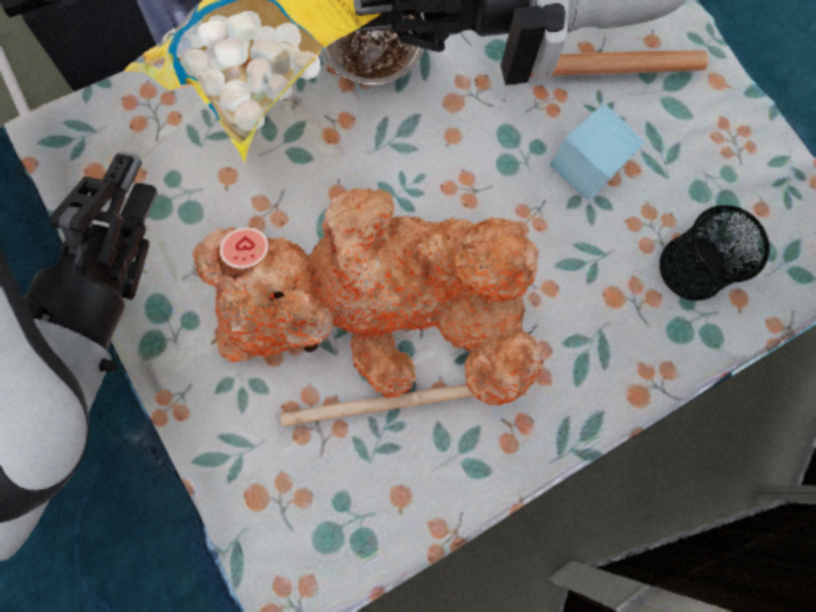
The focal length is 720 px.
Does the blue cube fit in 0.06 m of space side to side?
No

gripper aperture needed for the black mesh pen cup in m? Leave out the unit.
0.085

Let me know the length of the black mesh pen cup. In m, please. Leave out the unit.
0.127

